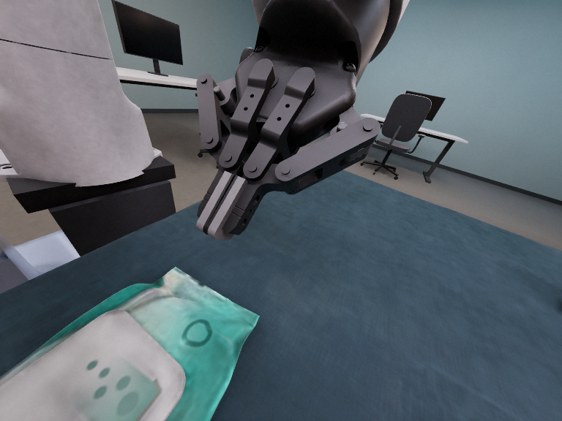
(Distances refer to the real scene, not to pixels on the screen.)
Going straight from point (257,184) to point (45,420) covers 13.0 centimetres.
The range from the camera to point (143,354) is 9.2 centimetres.
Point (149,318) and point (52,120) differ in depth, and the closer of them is point (149,318).
